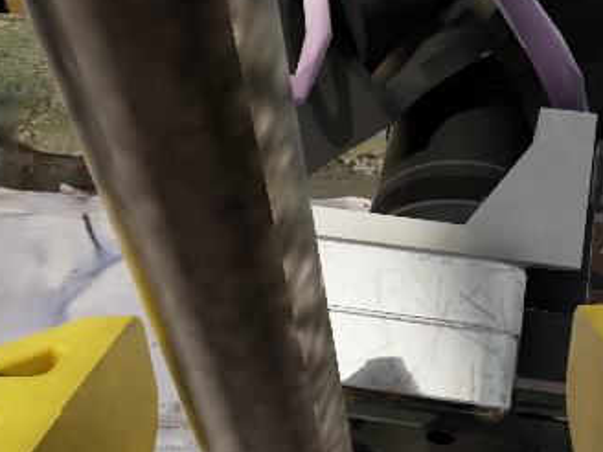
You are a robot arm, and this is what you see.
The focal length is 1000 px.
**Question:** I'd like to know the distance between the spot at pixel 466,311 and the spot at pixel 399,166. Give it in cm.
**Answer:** Approximately 12.4 cm.

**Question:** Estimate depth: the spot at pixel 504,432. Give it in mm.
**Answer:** Approximately 210 mm.

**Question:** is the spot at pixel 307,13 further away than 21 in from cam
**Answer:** No.

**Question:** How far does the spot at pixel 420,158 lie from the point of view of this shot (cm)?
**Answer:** Approximately 27.2 cm.

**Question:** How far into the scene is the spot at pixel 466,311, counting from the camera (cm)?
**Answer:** Approximately 15.8 cm.

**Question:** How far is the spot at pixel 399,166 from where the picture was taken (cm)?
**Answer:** Approximately 27.8 cm.

